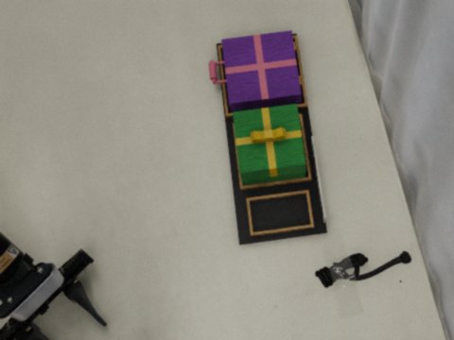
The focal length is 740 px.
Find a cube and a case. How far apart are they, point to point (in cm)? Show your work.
Cube: pixel (279, 144), depth ~ 99.8 cm
Case: pixel (270, 77), depth ~ 106.5 cm
Offset across the image ~ 9.9 cm
Depth offset = 106.5 - 99.8 = 6.7 cm
Straight-line distance = sqrt(offset across the image**2 + depth offset**2) = sqrt(9.9**2 + 6.7**2) = 12.0 cm
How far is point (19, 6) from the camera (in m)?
1.147
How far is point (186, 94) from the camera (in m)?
1.096
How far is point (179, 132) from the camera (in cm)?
107.7
